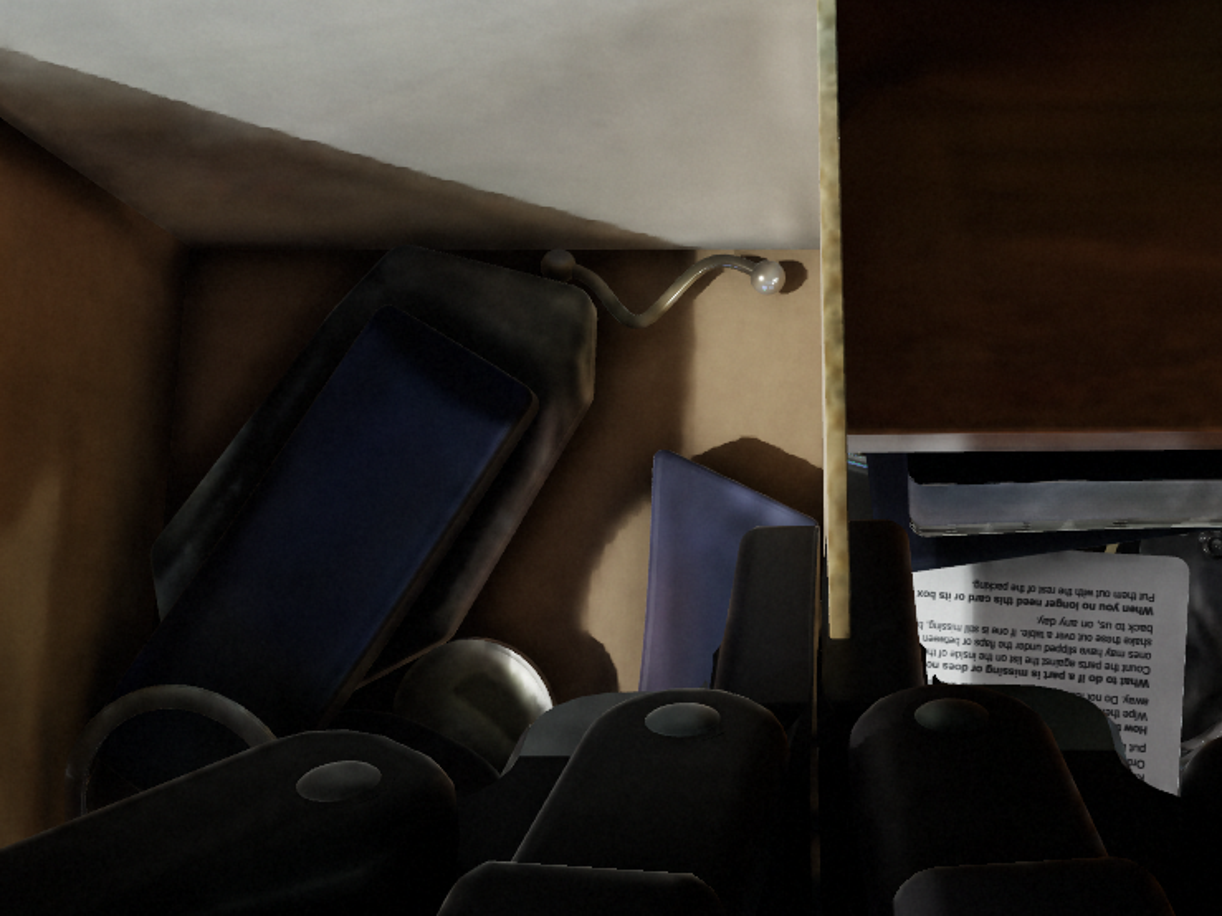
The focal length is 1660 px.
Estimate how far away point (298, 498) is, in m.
0.181
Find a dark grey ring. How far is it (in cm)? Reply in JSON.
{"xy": [176, 700], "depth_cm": 16.9}
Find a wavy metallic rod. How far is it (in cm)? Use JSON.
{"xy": [561, 268], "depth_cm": 19.8}
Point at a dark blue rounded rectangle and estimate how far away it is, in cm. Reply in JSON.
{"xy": [450, 395], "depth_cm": 18.4}
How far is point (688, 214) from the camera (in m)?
0.188
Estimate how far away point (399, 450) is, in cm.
18.2
